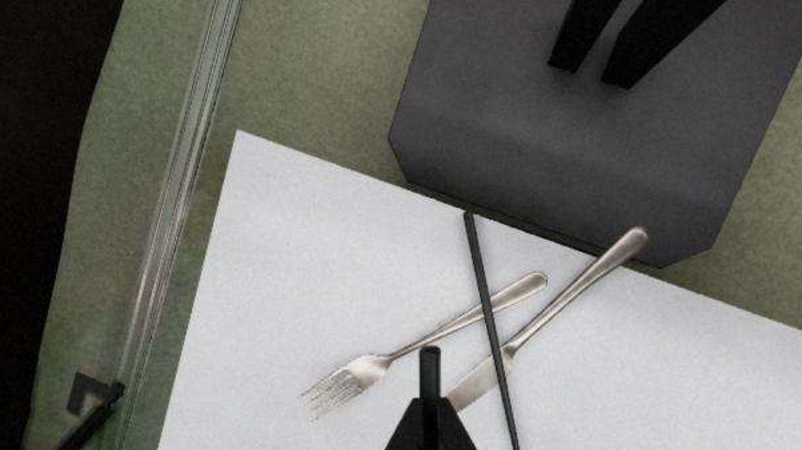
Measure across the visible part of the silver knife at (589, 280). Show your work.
True size ~ 13.1 cm
Edges: (502, 362), (647, 227)
Size in the image = sqrt((647 - 502)**2 + (362 - 227)**2) = 198 px
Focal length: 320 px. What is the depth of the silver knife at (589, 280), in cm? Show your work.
Distance = focal length * true size / size in the image = 320 * 13.1 / 198 = 21.2 cm
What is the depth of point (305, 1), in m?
0.837
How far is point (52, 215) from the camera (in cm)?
93.5
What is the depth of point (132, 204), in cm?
94.7
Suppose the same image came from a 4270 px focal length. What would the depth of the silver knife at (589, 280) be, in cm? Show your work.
Distance = focal length * true size / size in the image = 4270 * 13.1 / 198 = 282.5 cm
